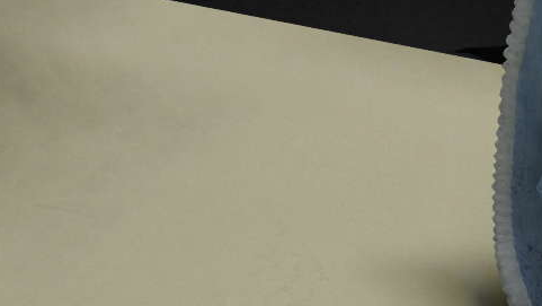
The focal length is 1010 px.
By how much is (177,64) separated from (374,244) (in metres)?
0.195

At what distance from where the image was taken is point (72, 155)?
0.498 m

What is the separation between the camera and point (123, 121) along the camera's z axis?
0.526 meters

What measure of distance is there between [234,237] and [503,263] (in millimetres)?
122

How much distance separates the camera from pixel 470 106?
54.9 centimetres

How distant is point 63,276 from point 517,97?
0.196 metres

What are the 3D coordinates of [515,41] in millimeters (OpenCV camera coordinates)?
(92, -42, 380)

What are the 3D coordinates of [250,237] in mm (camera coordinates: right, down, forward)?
(-9, 37, 443)

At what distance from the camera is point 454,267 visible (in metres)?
0.427

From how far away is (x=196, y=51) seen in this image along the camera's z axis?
598 millimetres

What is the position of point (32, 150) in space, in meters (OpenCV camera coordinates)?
(-0.116, -0.001, 0.500)

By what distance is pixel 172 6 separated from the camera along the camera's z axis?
652 millimetres

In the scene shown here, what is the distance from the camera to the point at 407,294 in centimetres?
41.1

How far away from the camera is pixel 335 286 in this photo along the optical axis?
41.5cm

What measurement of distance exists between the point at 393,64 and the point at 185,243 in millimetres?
207

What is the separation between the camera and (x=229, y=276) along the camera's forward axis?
16.51 inches

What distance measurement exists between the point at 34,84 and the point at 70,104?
3.1cm
